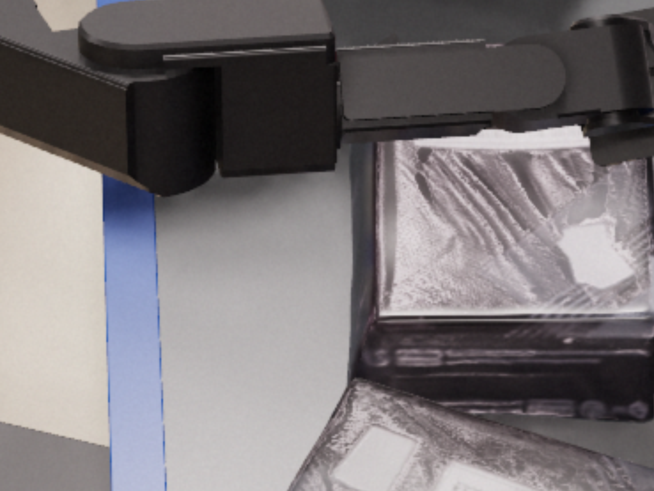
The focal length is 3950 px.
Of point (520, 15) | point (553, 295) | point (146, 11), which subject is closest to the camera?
point (146, 11)

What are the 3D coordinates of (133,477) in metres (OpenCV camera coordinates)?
(-0.148, 0.177, 3.017)

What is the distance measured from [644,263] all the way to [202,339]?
0.366 meters

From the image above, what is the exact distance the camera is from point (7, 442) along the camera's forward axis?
155.60 inches

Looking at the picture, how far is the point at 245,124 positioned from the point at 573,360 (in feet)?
1.580

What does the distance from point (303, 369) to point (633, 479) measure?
0.338 m

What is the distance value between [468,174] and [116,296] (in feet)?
1.007

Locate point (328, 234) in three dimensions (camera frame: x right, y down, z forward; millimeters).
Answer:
(1, -9, 3192)

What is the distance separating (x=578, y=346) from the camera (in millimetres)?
2968

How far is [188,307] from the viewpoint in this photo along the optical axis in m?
3.141

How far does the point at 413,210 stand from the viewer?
9.947ft

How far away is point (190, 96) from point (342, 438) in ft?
1.328

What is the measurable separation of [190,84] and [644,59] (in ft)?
1.022

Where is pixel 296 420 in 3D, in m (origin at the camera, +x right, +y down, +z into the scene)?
(-0.023, 0.136, 3.052)

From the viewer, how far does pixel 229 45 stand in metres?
2.573

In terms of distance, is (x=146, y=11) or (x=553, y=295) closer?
(x=146, y=11)

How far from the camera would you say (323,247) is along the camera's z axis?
10.440 ft

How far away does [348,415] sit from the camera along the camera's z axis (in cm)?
291.1

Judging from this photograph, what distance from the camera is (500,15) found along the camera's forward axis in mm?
3366

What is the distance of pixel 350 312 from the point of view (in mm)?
3130

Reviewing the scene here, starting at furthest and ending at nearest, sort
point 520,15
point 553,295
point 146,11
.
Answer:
point 520,15 → point 553,295 → point 146,11
